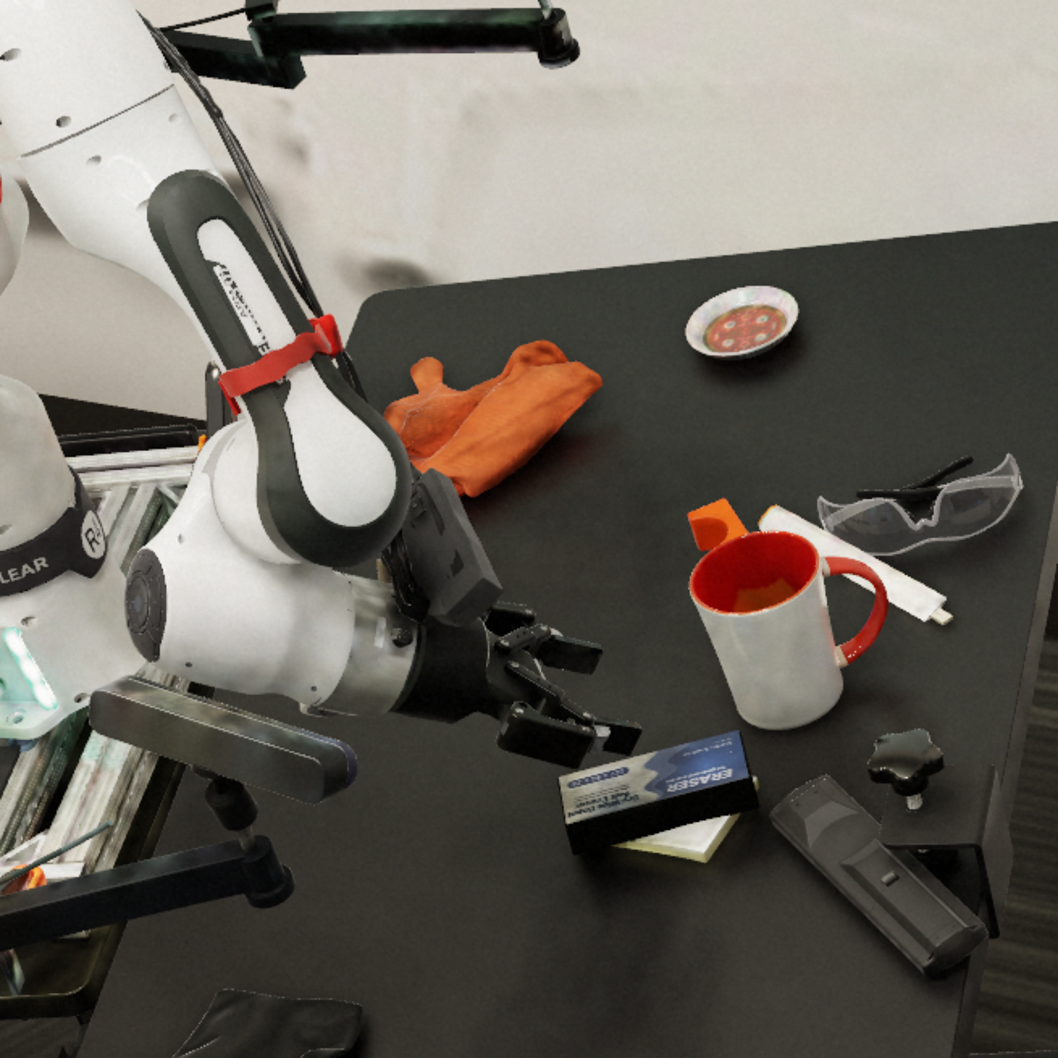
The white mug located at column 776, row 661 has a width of 0.4ft.
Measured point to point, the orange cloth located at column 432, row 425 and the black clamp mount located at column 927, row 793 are 2.1ft apart.
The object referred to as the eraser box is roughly 0.4ft long.
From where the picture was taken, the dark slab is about 9.8ft away.
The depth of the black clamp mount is 9.9ft.
